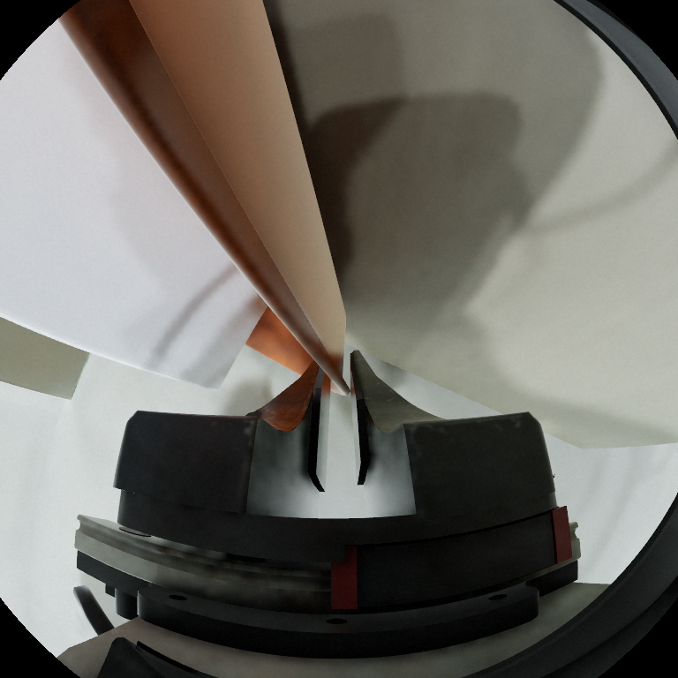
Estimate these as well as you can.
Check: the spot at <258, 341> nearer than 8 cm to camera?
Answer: No.
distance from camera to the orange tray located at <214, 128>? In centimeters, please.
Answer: 2.1 cm.
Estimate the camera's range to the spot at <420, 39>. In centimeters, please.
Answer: 3.0 cm.
